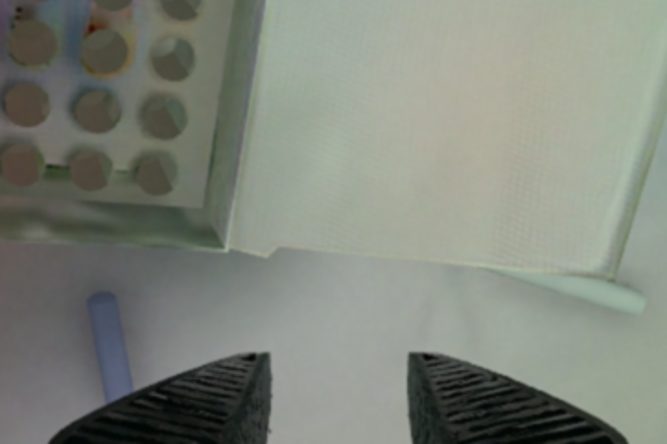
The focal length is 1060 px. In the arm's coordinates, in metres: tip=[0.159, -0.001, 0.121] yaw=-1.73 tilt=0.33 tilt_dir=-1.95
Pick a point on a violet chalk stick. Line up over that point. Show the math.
Violet chalk stick: at (109, 327)
Spot straight below the gripper: (223, 183)
Gap right in the picture ≈ -0.034 m
Gap up in the picture ≈ -0.034 m
Picture right, in the arm's axes = (cos(yaw), sin(yaw)) = (cos(-1.73), sin(-1.73)) = (-0.159, -0.987)
Picture up, in the arm's axes = (-sin(yaw), cos(yaw)) = (0.987, -0.159)
Move = gap right × picture right + gap up × picture up = -0.034 × (-0.159, -0.987) + (-0.034) × (0.987, -0.159) = (-0.028, 0.039) m
Goal = tip + move = (0.159, -0.001) + (-0.028, 0.039) = (0.131, 0.038) m
Distance to move = √((-0.028)² + 0.039²) = 0.048 m
Lined up before moving (within 0.02 m)? 0.048 ≥ 0.02, so no
